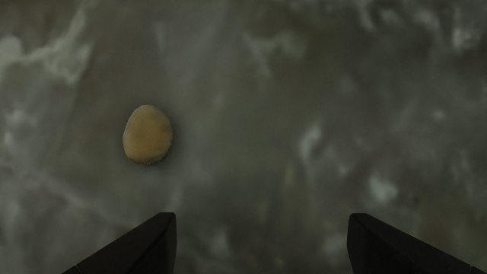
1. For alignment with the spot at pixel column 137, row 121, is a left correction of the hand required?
Yes.
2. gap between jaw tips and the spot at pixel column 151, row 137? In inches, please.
4.2 in.
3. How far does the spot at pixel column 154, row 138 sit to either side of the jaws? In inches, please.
Left: 1.8 in.
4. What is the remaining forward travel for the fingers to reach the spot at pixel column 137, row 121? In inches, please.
3.9 in.
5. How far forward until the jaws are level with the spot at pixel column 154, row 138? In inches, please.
3.8 in.
